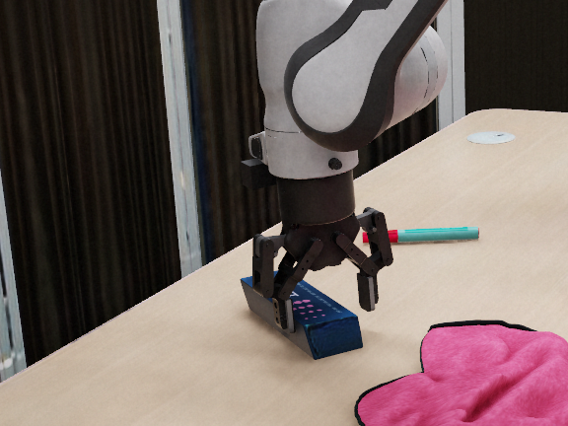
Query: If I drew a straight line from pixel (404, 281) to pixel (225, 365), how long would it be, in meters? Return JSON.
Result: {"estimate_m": 0.28}
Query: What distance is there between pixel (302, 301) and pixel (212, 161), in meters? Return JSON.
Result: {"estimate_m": 0.87}
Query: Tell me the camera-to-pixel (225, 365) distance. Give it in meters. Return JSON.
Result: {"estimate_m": 1.19}
